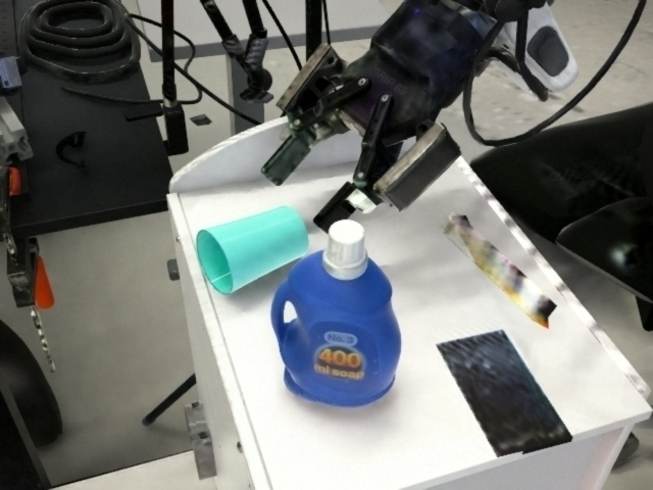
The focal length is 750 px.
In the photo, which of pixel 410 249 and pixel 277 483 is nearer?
pixel 277 483

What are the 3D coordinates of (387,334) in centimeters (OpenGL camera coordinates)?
(3.4, -5.0, -42.0)

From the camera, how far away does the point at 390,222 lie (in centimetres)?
59.1

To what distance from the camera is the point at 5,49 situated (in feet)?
3.380

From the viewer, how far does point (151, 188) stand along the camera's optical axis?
82.1 centimetres

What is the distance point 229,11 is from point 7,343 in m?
0.667

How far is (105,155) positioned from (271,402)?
0.503 metres

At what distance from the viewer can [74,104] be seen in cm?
94.8

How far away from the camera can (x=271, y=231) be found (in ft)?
1.704

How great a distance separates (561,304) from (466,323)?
0.237ft

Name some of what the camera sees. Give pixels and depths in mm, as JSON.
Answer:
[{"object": "blue bottle", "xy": [344, 373], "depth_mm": 427}, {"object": "teal cup", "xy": [258, 244], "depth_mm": 511}]

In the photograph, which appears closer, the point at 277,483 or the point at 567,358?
the point at 277,483

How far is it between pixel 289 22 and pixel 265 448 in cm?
96.7

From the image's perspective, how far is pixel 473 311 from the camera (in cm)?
52.1

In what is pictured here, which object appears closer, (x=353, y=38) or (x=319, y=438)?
(x=319, y=438)

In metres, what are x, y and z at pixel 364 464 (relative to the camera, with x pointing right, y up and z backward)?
(0.022, -0.127, -0.430)

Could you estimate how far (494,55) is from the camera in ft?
1.614

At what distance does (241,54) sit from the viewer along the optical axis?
84.7cm
